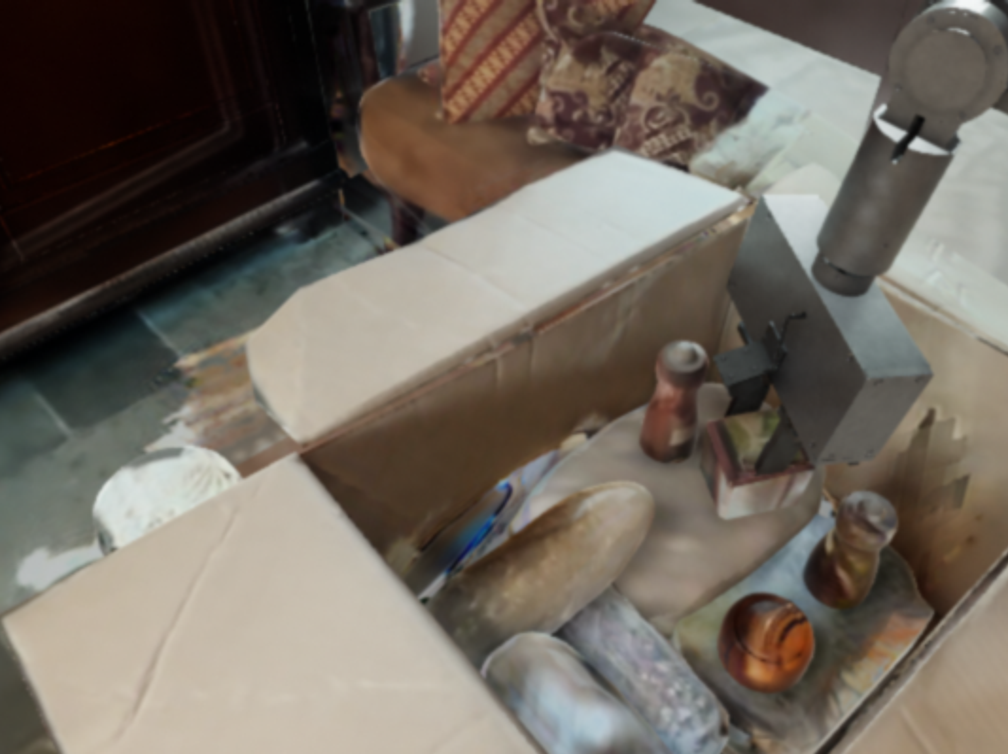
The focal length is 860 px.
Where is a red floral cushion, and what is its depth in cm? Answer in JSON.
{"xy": [625, 70], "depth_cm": 124.1}
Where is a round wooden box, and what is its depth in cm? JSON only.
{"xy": [772, 639], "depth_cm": 61.7}
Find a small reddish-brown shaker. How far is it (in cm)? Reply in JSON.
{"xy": [670, 433], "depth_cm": 70.7}
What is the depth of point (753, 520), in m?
0.705
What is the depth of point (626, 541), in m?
0.622
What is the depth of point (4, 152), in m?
1.220
